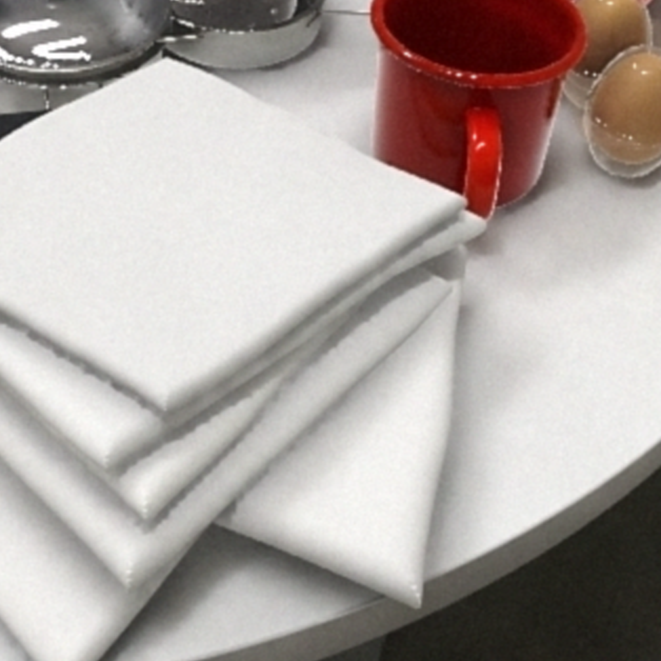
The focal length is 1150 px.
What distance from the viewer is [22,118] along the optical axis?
46.7cm

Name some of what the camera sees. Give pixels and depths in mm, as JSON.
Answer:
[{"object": "red mug", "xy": [447, 89], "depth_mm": 452}, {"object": "folded white cloths", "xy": [175, 224], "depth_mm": 385}]

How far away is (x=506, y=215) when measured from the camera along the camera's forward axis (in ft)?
1.66

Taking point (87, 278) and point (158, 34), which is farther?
point (158, 34)

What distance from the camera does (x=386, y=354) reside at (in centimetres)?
40.3

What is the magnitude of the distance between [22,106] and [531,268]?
0.772ft

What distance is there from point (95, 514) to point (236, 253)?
0.306ft

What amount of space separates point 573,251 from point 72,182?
0.717 feet

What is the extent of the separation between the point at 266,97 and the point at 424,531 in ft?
0.86

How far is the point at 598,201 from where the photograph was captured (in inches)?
20.30

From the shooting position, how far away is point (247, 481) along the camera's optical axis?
363mm

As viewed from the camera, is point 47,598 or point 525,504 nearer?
point 47,598

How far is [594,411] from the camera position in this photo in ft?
1.43

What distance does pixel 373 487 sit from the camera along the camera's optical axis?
1.219 feet

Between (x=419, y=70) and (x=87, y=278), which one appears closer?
(x=87, y=278)

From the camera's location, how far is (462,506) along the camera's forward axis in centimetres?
40.7

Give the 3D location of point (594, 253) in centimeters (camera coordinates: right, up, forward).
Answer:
(11.5, 3.3, 49.3)

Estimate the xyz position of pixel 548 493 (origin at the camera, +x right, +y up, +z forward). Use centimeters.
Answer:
(7.8, -5.7, 41.2)
